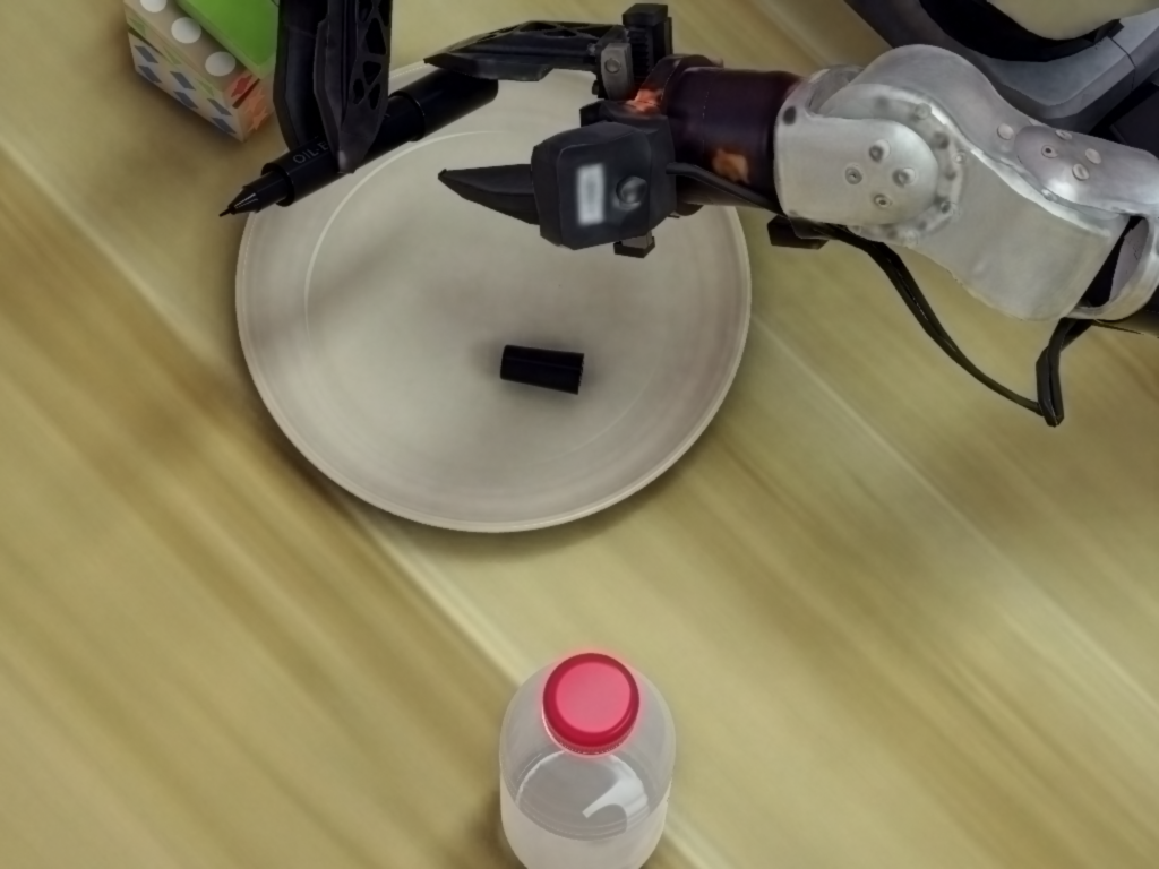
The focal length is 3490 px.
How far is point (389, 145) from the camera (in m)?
1.231
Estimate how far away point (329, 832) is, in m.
1.279
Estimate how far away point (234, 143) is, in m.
1.368
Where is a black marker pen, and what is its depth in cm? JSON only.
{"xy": [272, 186], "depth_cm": 119.6}
